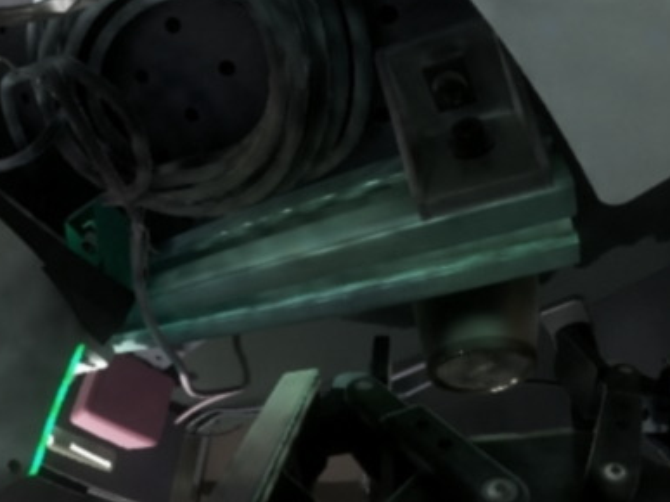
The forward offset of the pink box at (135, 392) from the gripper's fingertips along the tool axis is 9 cm.
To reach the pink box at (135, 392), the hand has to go left.
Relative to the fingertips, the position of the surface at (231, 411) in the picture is lower.
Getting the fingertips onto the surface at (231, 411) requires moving 20 cm left, 17 cm down and 17 cm forward.
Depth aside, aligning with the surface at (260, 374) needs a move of 15 cm left and 9 cm down.
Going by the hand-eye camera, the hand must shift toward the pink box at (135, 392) down.
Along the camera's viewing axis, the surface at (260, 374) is 32 cm out.
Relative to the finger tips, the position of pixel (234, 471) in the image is lower.
